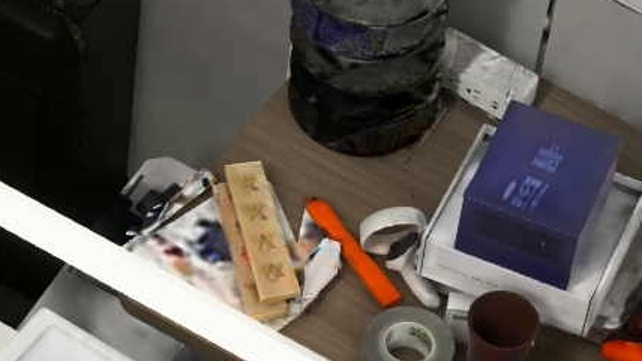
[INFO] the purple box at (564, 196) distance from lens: 4.35 meters
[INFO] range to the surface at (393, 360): 4.43 meters
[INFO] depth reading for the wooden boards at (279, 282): 4.49 meters
